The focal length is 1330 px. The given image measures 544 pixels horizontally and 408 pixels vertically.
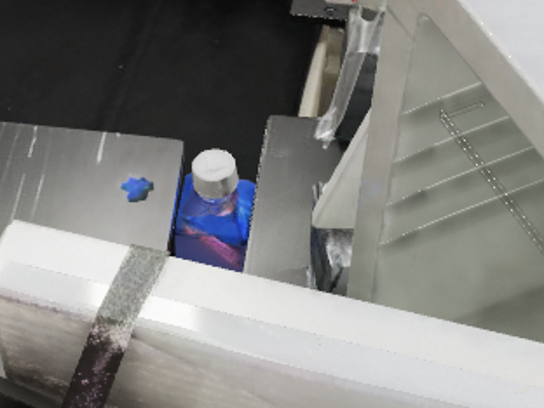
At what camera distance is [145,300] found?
1.871 feet

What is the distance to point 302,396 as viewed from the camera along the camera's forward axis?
56.5 cm

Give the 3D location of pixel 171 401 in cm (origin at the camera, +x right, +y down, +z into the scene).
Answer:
(-4.5, 8.9, 60.0)

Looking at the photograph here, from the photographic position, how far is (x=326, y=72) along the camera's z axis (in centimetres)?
138.7

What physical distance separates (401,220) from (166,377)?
0.343 metres

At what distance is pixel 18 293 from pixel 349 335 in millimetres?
144

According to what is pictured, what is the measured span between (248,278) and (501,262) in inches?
17.97

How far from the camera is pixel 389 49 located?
2.584 ft

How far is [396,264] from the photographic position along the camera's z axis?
93.3 cm

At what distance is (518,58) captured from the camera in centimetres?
66.7

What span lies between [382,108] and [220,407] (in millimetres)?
292

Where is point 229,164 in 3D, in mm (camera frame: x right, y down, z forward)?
(-38, -35, 1185)

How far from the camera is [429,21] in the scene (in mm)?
745

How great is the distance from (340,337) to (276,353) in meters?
0.028

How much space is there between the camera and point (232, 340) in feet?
1.842

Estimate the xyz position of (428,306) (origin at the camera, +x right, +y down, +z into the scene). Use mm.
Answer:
(116, 76, 1000)

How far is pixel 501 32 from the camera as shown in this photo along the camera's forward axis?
677 mm

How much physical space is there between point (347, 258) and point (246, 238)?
18.5 cm
